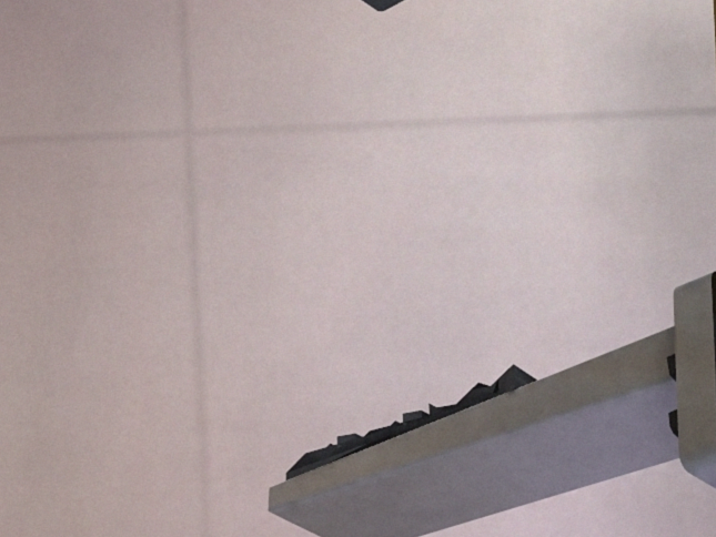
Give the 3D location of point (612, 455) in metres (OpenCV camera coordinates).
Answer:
(0.035, 0.026, 0.364)

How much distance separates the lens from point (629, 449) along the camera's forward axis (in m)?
0.362

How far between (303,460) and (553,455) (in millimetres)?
42

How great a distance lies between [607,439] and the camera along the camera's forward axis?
360 millimetres

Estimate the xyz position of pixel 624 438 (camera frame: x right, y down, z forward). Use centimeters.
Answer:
(3.6, 2.3, 35.9)

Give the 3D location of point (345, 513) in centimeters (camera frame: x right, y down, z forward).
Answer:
(-0.2, 3.6, 38.8)

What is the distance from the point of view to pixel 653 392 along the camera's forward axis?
346 millimetres

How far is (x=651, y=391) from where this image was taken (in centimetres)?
34.6

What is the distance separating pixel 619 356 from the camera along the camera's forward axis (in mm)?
350

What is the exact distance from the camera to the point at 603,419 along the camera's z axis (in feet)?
1.162

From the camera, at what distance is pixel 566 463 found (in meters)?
0.367

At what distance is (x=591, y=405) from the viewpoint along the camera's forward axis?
351 mm

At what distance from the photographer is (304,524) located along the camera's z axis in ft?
1.287
